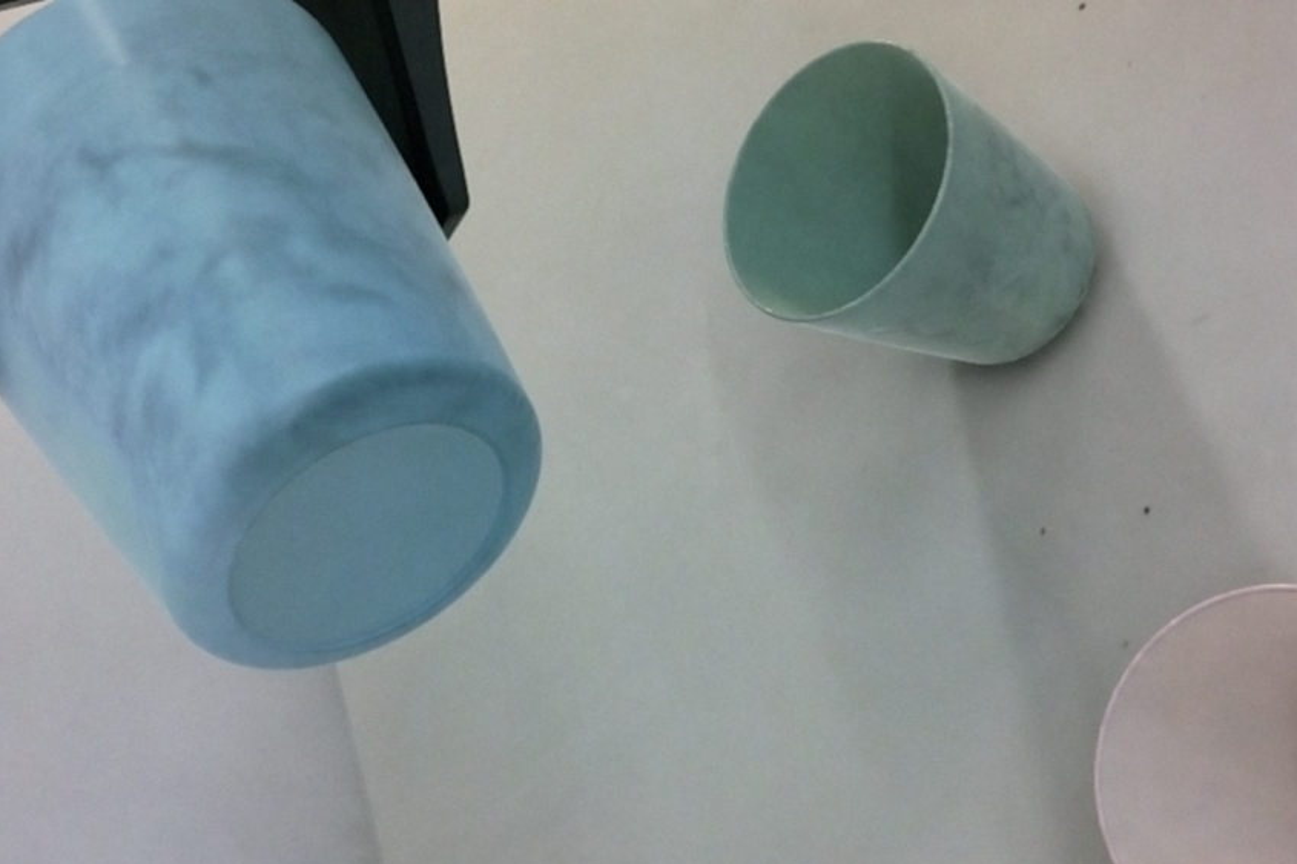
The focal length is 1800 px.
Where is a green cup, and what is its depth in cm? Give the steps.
Pixel: (843, 180)
Edge pixels: (760, 113), (1037, 348)
Span in pixels = sqrt((1037 - 760)^2 + (348 - 113)^2) = 363 px
True span: about 10.1 cm
Depth = focal length * true span / span in pixels = 1800 * 10.1 / 363 = 50.1 cm
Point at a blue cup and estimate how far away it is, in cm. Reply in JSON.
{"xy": [232, 413], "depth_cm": 22.3}
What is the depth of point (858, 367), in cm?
56.1
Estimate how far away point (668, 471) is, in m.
0.618
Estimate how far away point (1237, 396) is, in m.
0.462
